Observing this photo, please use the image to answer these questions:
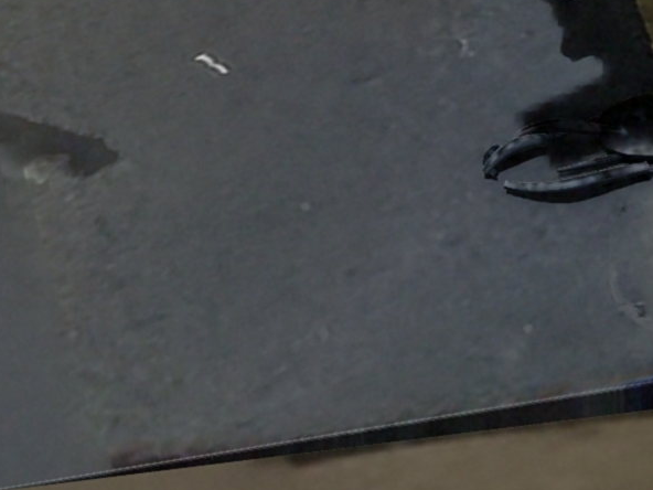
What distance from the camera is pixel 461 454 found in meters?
1.03

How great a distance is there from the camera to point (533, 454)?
103.2cm

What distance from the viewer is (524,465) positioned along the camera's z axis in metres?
1.03

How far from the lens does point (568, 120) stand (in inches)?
45.55

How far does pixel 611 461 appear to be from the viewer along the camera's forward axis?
3.375ft

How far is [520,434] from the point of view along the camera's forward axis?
3.404 ft

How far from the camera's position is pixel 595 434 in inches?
40.78

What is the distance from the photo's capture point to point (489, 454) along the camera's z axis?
3.390ft
